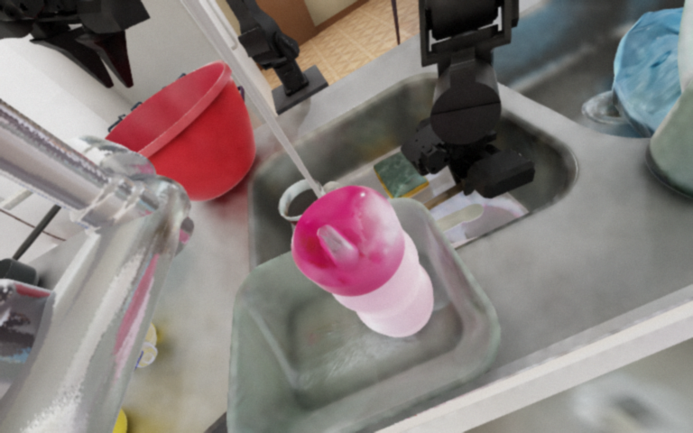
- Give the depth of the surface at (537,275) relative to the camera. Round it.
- 0.21 m
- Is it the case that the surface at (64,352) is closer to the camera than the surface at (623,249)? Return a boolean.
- true
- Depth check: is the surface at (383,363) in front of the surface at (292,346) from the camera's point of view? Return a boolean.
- true
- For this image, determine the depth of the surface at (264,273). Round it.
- 0.24 m
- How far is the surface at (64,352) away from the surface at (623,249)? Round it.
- 0.33 m
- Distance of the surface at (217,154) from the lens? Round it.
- 0.39 m
